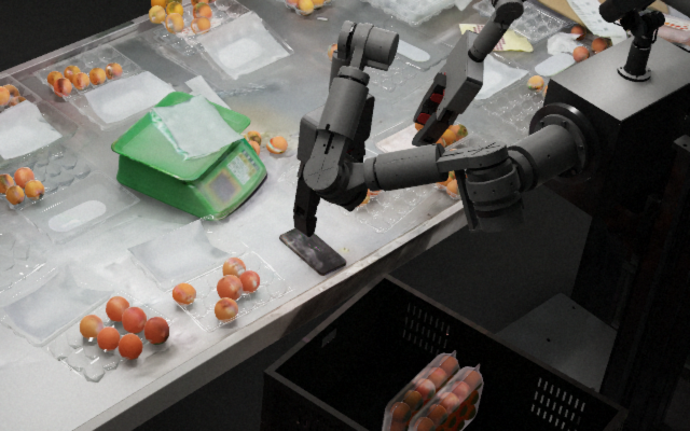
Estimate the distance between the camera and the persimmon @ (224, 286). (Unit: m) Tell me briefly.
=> About 2.89 m.
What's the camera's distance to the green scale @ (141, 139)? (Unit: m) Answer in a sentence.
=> The camera is 3.17 m from the green scale @ (141, 139).
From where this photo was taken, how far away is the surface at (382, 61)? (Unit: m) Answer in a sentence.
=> I'd say 2.66 m.
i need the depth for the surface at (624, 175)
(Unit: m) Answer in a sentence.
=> It's 2.76 m away.
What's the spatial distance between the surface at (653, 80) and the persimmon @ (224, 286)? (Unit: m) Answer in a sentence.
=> My estimate is 0.97 m.
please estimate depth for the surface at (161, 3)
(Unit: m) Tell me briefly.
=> Estimated at 3.70 m.
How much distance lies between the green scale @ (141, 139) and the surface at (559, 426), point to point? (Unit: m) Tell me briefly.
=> 1.14 m or so.
